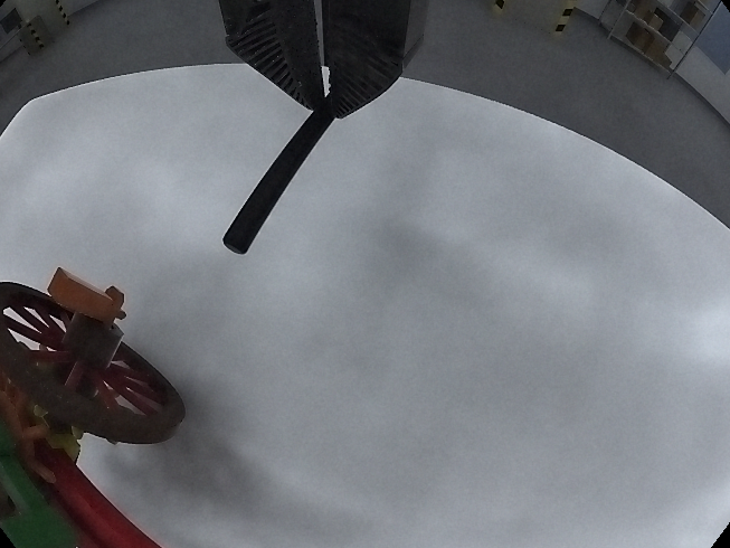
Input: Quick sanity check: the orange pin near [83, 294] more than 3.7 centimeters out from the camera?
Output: Yes
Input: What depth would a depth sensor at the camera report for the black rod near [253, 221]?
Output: 9.7 centimeters
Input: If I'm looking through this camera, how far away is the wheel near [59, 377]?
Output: 7.1 centimeters
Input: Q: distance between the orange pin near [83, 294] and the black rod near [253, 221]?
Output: 6.9 centimeters
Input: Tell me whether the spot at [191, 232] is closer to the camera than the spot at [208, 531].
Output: No
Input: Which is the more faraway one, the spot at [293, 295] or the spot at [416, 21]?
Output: The spot at [293, 295]
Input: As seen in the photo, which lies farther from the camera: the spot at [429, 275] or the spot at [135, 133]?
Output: The spot at [135, 133]
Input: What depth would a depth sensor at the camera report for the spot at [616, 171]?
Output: 20.2 centimeters
